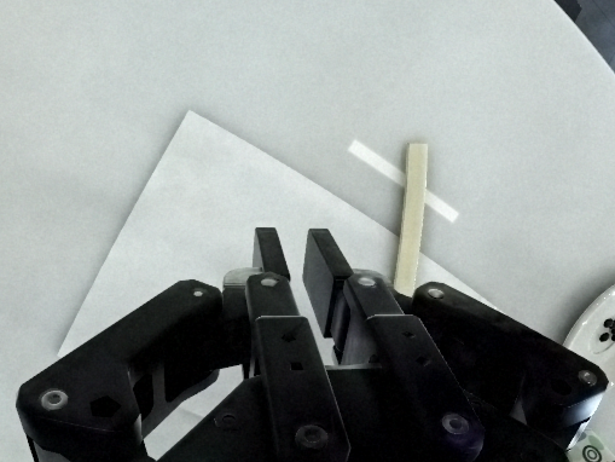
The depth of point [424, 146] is 0.25 m.
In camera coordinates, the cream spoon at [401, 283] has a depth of 0.27 m.
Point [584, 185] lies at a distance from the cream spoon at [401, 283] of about 0.14 m.
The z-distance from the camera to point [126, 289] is 0.25 m.
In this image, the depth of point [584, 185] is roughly 0.28 m.
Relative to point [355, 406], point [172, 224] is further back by 0.16 m.
